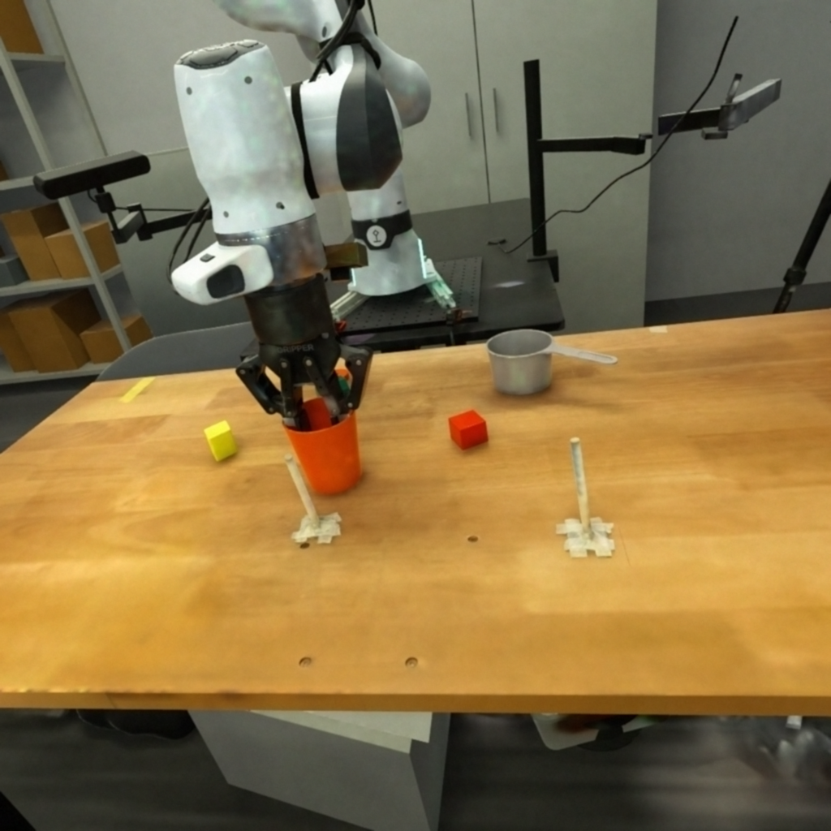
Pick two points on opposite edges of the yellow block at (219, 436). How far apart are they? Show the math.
Real size ~ 4.3 cm
Edges: (215, 424), (227, 456)
Size in the image = sqrt((227 - 215)**2 + (456 - 424)**2) = 34 px
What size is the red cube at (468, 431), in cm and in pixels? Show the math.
Real size ~ 4.1 cm
Edges: (462, 413), (474, 446)
Size in the image = sqrt((474 - 462)**2 + (446 - 413)**2) = 35 px
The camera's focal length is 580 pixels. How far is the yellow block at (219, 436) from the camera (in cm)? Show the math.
Distance from the camera = focal length * real size / size in the image = 580 * 4.3 / 34 = 73.4 cm
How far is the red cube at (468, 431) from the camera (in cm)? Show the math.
Distance from the camera = focal length * real size / size in the image = 580 * 4.1 / 35 = 67.9 cm
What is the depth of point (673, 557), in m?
0.47
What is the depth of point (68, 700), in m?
0.45
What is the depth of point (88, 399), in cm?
95.2
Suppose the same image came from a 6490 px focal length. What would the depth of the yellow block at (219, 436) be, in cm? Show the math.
Distance from the camera = focal length * real size / size in the image = 6490 * 4.3 / 34 = 820.8 cm
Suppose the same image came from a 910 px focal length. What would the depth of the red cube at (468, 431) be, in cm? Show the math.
Distance from the camera = focal length * real size / size in the image = 910 * 4.1 / 35 = 106.6 cm
